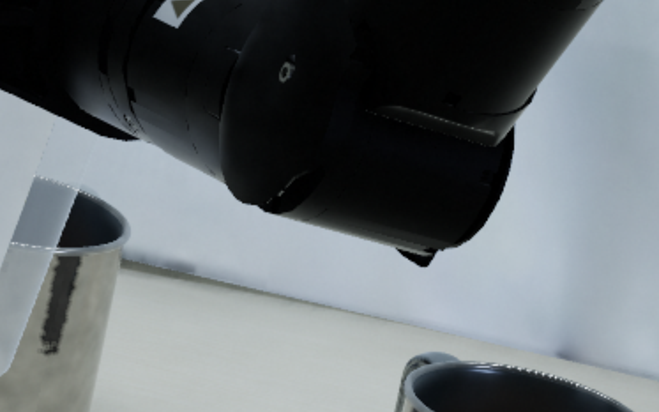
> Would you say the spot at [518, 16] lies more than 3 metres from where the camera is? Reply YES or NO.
NO
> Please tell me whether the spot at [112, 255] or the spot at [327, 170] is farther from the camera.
That's the spot at [112, 255].
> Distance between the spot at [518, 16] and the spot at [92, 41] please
That's roughly 0.18 metres.
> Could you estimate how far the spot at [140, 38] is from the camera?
Approximately 1.45 metres.
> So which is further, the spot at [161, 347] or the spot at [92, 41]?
The farther one is the spot at [161, 347].
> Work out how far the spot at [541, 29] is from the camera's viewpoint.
The depth is 1.33 metres.
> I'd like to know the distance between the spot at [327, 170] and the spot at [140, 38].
Best guess: 0.11 metres.
